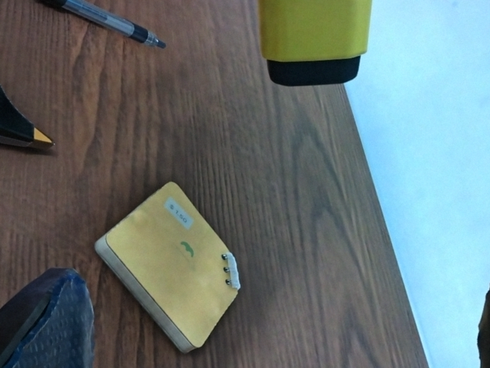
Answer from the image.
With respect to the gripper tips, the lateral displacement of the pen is 4.4 in left.
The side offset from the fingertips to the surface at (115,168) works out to 4.2 in left.
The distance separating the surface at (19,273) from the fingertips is 10.8 in.
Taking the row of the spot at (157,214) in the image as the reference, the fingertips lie below it.
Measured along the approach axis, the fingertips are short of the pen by 15.4 in.
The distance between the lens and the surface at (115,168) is 16.7 in.
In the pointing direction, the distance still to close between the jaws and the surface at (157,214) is 9.8 in.
